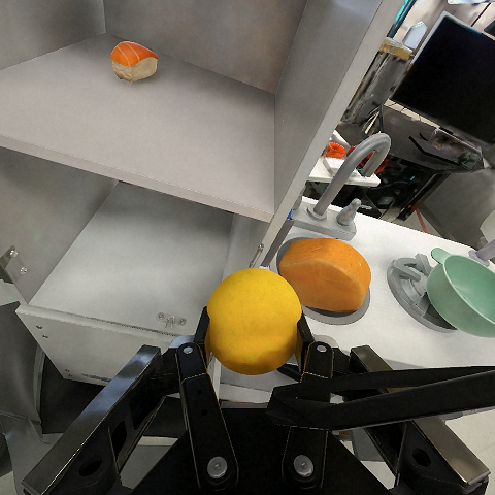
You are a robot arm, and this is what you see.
The gripper, to aim squarely at the tap knob at pixel <351, 209>, must move in the image up.
The gripper, to aim squarely at the tap spout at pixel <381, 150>, must move in the image up.
In camera coordinates, the light green bowl at pixel <483, 292> has a depth of 39.4 centimetres.
The tap knob at pixel <351, 209> lies to the gripper's right.
Along where the gripper points, the separation between its tips and the tap spout is 28.2 centimetres.
For alignment with the light green bowl at pixel <483, 292>, the direction of travel is right.
The camera is separated from the tap knob at pixel <351, 209> by 44.1 centimetres.
In the left-right direction, the tap spout is displaced from the claw by 20.6 centimetres to the right.
